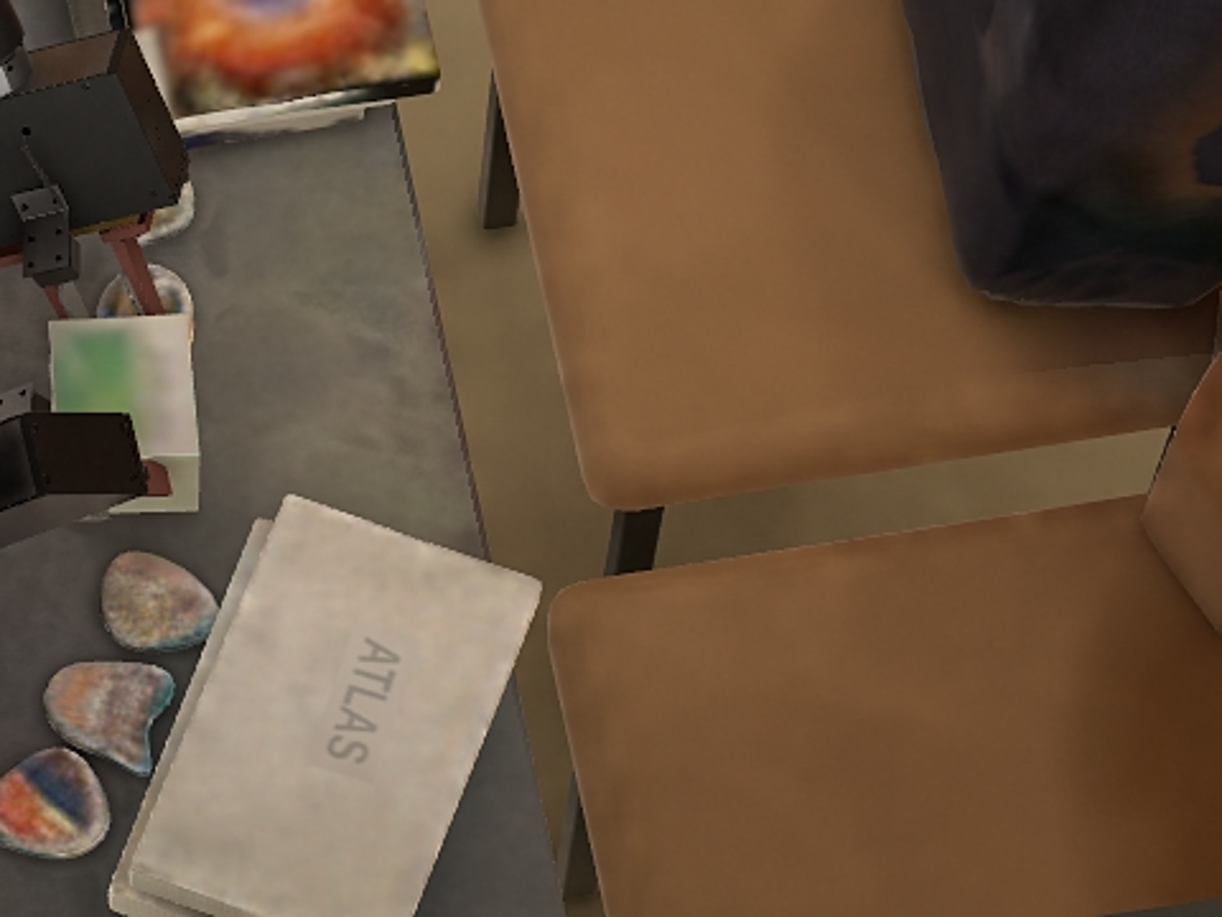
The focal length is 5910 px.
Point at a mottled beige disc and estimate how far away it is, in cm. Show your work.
Position in the image: (174, 610)
Edges: (135, 649), (176, 565)
Size in pixels = sqrt((176 - 135)^2 + (649 - 565)^2) = 93 px
Actual size ≈ 5.3 cm
Depth = focal length * actual size / size in pixels = 5910 * 5.3 / 93 = 336.8 cm
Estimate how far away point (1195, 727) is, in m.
3.478
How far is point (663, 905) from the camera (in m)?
3.423
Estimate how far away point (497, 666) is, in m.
3.080
